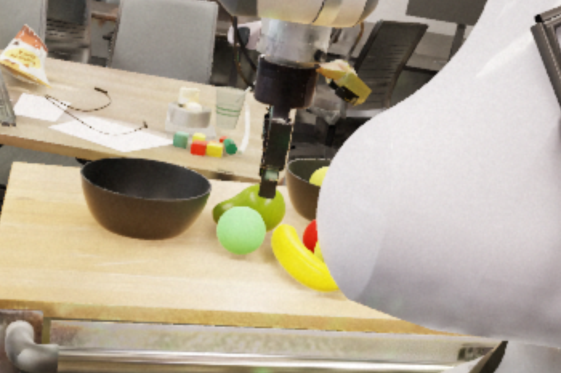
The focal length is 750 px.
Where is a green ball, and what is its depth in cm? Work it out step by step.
Pixel: (238, 236)
Edge pixels: (216, 230), (265, 230)
Size in pixels = 265 - 216 = 49 px
Actual size: about 6.0 cm
Distance from the camera = focal length * actual size / size in pixels = 750 * 6.0 / 49 = 91.8 cm
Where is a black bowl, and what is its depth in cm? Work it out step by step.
Pixel: (114, 186)
Edge pixels: (85, 198), (207, 198)
Size in pixels = 207 - 85 = 122 px
Actual size: about 15.2 cm
Distance from the camera = focal length * actual size / size in pixels = 750 * 15.2 / 122 = 93.4 cm
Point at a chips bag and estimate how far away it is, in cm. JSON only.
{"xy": [18, 63], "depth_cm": 236.5}
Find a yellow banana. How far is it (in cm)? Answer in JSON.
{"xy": [284, 242], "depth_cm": 90.6}
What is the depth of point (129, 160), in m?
1.03
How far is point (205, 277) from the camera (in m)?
0.85
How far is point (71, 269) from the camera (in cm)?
81.9
